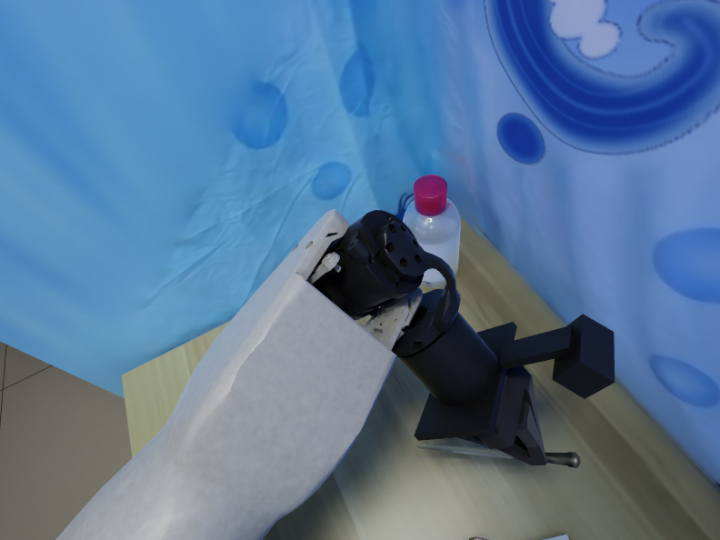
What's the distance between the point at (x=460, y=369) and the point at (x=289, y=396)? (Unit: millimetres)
127 mm

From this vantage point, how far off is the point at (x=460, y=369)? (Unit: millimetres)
287 mm

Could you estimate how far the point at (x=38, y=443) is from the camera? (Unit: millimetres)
1367 mm

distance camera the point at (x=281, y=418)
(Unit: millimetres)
220 mm

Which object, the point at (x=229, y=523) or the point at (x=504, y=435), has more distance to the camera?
The point at (x=504, y=435)

